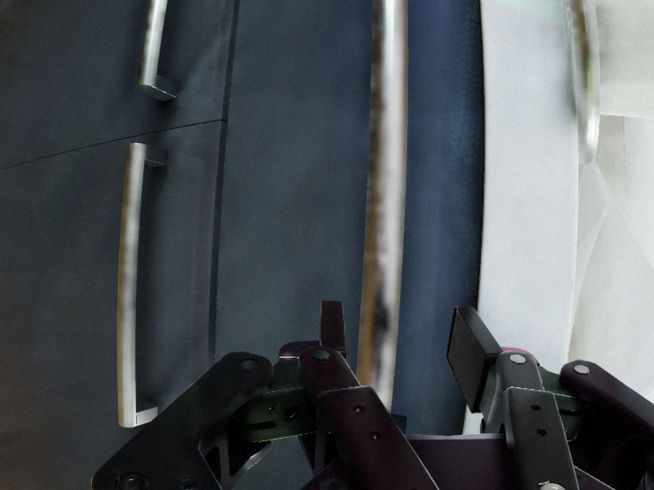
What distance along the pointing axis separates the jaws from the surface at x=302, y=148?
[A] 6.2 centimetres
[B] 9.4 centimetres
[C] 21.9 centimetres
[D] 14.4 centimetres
[B]

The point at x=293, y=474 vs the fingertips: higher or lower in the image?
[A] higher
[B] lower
[B]

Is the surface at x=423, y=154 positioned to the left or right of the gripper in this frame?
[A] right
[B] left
[A]

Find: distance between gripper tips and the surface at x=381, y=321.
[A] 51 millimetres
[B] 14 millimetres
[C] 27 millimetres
[B]

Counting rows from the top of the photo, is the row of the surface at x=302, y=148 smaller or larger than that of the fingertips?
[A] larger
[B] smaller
[B]

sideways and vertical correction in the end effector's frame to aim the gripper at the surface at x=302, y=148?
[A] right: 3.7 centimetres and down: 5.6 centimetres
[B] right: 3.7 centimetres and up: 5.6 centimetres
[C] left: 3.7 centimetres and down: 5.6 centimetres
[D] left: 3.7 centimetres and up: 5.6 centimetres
[D]

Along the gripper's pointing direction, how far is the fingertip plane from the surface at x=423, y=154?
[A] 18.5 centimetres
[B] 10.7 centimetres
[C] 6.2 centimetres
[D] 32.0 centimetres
[C]

